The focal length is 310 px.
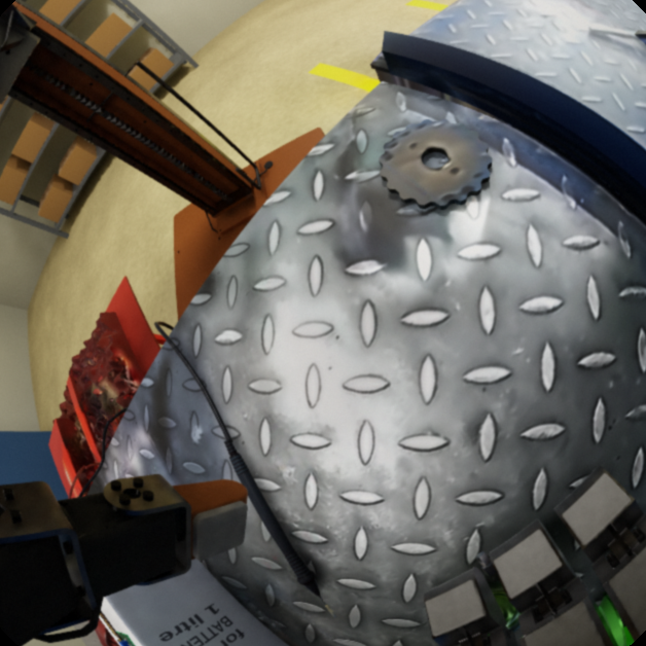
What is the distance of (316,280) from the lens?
7.53 inches

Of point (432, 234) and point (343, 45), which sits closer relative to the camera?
point (432, 234)

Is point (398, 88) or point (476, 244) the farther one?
point (398, 88)

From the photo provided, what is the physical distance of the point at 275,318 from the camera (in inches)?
7.82

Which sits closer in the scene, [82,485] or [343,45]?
[82,485]

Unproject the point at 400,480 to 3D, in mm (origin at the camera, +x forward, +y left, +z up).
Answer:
(151, -43, -87)

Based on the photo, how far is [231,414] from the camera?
201 mm

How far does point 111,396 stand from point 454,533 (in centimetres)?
87.3

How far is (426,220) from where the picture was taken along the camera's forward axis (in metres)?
0.169

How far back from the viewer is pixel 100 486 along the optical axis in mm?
267

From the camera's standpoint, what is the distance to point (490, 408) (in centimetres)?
13.9

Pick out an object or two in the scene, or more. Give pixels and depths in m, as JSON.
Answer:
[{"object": "metal sprocket", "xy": [469, 164], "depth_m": 0.157}, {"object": "black multimeter probe", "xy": [301, 576], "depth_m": 0.148}]

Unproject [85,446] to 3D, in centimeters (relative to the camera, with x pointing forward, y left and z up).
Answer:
(74.6, 78.5, -41.1)

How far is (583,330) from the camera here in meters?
0.123

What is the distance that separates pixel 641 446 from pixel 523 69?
28.3 cm

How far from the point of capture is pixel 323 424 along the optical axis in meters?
0.174

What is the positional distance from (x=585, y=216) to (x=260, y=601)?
35.1 centimetres

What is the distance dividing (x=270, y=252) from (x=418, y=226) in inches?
4.01
